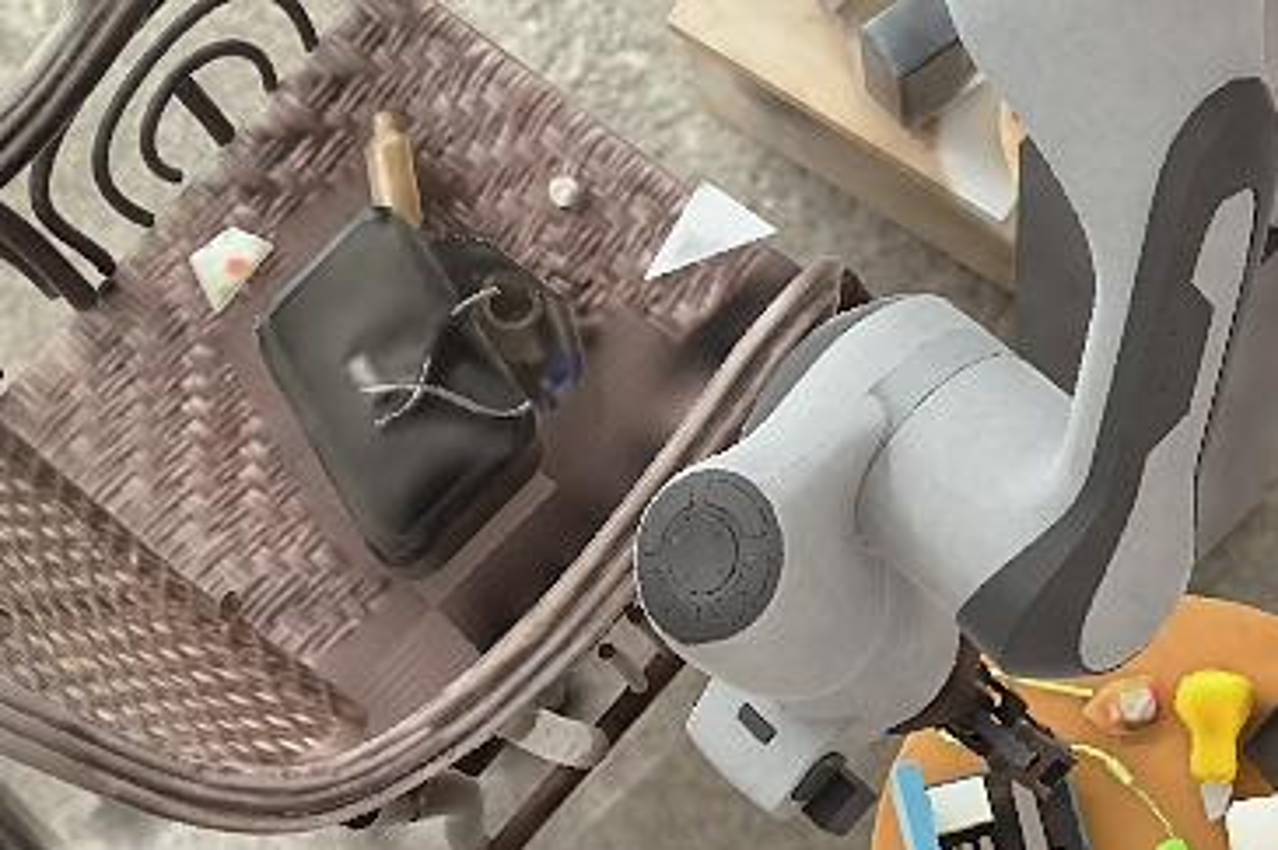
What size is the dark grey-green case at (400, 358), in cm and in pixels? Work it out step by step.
True span ≈ 23.2 cm
Endpoints: (304, 262), (524, 482)
Apparent span = sqrt((524 - 304)^2 + (482 - 262)^2) = 311 px
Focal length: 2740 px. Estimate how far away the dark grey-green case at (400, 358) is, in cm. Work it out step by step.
Distance = focal length * true span / apparent span = 2740 * 23.2 / 311 = 204.4 cm
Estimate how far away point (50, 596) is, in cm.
184.1
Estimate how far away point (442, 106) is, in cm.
212.0
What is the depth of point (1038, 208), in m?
1.644
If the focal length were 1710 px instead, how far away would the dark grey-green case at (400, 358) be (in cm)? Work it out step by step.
Distance = focal length * true span / apparent span = 1710 * 23.2 / 311 = 127.6 cm
